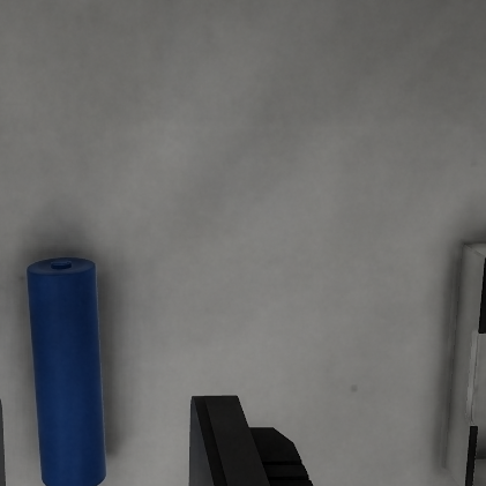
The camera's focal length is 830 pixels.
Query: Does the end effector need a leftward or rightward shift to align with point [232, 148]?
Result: right
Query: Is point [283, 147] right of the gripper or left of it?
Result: right
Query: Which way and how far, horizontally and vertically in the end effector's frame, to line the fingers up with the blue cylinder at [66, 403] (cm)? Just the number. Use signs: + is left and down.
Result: +0.8, +1.2
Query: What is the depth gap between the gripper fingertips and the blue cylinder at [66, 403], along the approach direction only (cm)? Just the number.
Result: 5.1
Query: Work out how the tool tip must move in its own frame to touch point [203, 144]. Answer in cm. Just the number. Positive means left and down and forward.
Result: -2.1, -4.1, +6.7
